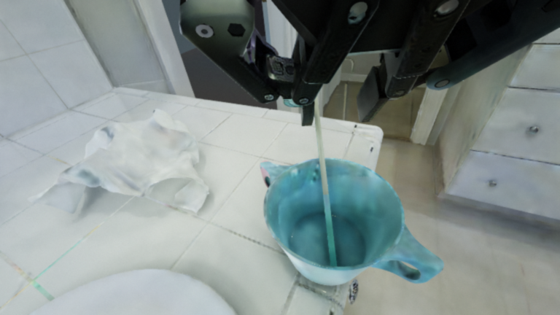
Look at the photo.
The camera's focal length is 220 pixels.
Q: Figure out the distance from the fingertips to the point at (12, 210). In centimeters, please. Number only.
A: 39.0
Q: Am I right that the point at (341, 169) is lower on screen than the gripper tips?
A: yes
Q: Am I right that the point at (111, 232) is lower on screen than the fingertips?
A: yes
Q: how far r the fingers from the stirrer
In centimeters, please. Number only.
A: 4.0
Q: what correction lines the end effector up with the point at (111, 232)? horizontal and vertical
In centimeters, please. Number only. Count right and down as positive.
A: [-22.2, 9.1]
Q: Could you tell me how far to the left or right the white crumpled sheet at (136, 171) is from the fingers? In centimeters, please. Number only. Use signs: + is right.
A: -21.0
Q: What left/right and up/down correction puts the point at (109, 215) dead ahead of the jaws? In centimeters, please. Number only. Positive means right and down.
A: [-23.9, 7.3]
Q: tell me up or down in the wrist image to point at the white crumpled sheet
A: down
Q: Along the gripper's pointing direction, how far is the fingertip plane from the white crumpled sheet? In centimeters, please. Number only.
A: 8.5
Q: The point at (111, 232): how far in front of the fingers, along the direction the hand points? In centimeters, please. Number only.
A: 7.9
